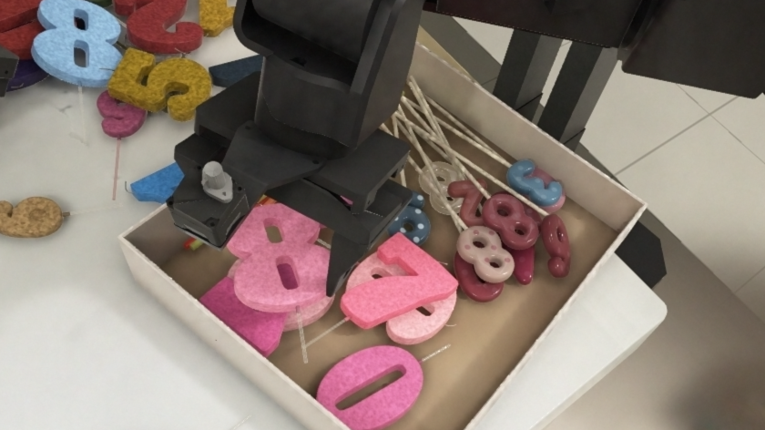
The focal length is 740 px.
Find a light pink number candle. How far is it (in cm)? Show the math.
Location: (403, 330)
Endpoints: (389, 337), (452, 310)
Apparent size = √((452 - 389)² + (337 - 310)²) = 69 px
Real size ≈ 4.9 cm
Distance from the camera = focal length · real size / apparent size = 740 · 4.9 / 69 = 52.6 cm
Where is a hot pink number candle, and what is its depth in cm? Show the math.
Location: (382, 411)
Endpoints: (358, 351), (416, 400)
Apparent size = √((416 - 358)² + (400 - 351)²) = 76 px
Real size ≈ 5.0 cm
Distance from the camera = focal length · real size / apparent size = 740 · 5.0 / 76 = 48.7 cm
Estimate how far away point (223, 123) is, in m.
0.380
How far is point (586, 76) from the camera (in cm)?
102.7
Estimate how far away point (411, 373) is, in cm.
48.9
